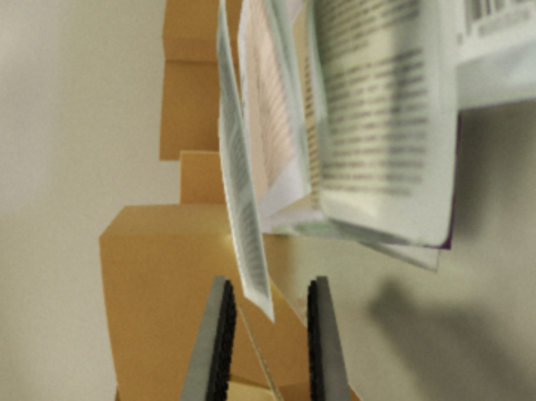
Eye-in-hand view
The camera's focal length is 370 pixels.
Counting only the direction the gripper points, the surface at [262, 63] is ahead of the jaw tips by 2 centimeters.
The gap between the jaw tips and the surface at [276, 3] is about 11 centimeters.
